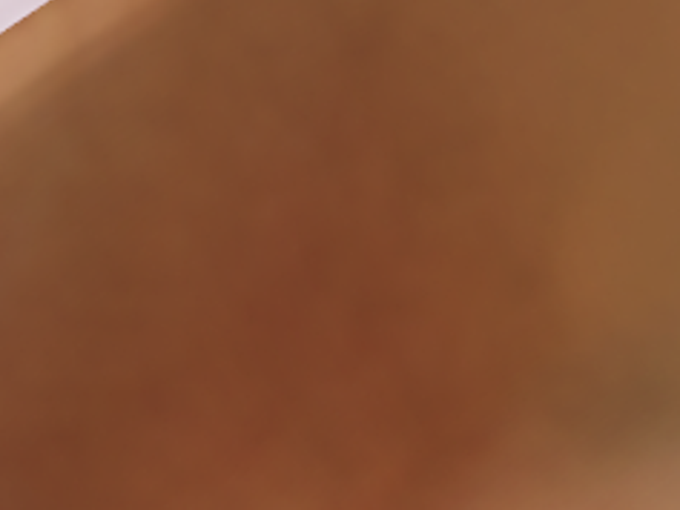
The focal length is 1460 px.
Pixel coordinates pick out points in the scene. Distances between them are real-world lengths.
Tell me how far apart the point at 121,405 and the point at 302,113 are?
2.8cm

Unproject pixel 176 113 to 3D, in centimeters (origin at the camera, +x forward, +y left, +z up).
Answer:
(11.5, 1.3, 1.1)

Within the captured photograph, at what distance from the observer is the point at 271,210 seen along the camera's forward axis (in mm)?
122

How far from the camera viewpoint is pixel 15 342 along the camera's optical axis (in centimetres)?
10.7

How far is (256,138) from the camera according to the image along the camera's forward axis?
0.120m

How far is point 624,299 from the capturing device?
0.138m

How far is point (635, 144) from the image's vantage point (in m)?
0.137

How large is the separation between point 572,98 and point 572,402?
2.8 cm

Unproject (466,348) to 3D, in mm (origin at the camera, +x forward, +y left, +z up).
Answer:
(132, -11, -8)

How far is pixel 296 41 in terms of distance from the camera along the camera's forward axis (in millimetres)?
120

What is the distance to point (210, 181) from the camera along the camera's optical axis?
11.8cm

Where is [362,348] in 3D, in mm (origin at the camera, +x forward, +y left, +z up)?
(128, -2, -8)

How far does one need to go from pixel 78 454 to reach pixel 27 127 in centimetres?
2.4

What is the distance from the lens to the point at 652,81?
0.136 metres

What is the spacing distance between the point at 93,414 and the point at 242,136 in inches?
0.97

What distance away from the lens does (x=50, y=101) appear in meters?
0.106
